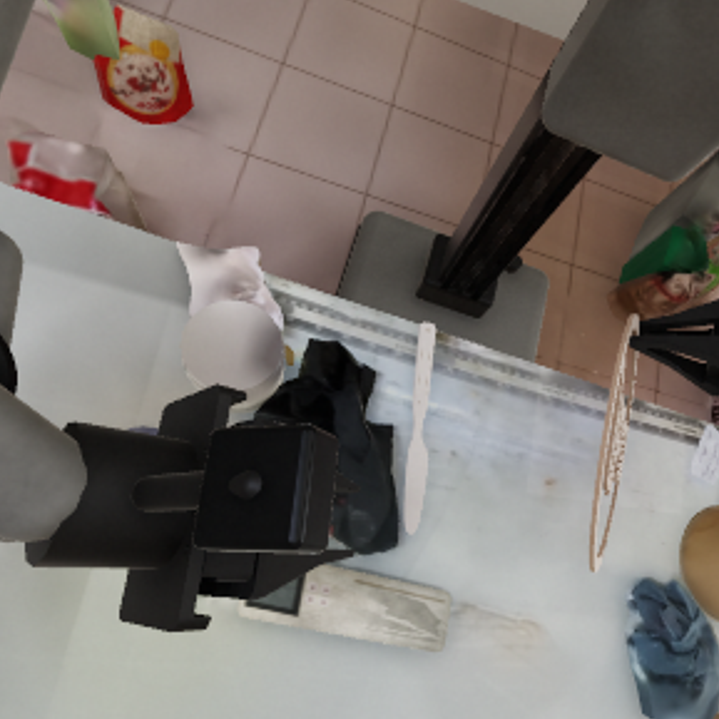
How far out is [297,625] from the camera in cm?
43.4

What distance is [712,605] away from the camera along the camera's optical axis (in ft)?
1.516

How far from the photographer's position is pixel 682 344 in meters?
0.368

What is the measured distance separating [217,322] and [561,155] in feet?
1.711

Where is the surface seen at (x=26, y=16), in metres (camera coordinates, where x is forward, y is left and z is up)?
(0.267, 0.132, 0.142)

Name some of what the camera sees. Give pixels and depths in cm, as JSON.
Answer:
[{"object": "long white plastic strip", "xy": [424, 366], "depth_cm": 51.8}, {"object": "crumpled blue cloth", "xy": [665, 667], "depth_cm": 44.1}]

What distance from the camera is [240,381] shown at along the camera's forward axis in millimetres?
418

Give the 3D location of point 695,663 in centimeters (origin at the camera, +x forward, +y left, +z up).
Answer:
(43.7, -29.1, -26.3)

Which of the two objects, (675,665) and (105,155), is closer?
(675,665)

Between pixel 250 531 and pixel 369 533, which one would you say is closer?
pixel 250 531

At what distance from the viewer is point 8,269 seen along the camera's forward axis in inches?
9.82

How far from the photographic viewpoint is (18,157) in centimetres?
110.6

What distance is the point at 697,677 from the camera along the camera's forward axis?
435 millimetres

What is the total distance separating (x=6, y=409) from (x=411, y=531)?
0.335 m

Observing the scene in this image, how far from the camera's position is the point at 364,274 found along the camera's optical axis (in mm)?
1244

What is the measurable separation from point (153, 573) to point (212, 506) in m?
0.087
